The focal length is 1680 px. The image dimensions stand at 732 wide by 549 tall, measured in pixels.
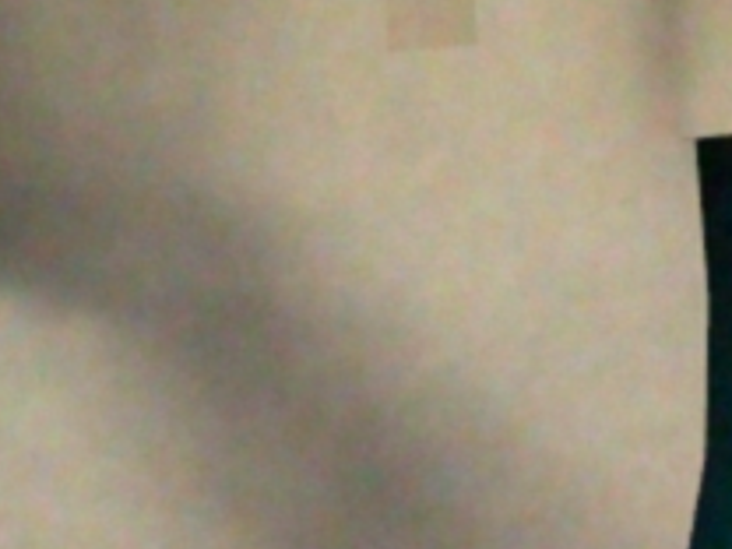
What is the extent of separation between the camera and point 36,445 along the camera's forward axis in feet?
0.38

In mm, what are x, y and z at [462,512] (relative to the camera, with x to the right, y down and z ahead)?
(6, 15, 107)

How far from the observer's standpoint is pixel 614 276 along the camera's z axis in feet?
0.35

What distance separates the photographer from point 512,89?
10.9 cm

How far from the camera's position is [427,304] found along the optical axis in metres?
0.11

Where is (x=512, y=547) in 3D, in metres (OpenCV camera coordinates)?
(0.009, 0.017, 0.106)

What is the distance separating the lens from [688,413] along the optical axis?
0.343ft

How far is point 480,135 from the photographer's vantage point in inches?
4.29

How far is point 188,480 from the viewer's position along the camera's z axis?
112 millimetres

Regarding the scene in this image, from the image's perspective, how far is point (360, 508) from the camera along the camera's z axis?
0.11 m

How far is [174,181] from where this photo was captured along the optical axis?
113 millimetres

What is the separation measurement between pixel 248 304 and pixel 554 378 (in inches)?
0.82

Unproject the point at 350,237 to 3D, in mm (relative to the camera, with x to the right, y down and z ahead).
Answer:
(-1, -2, 111)
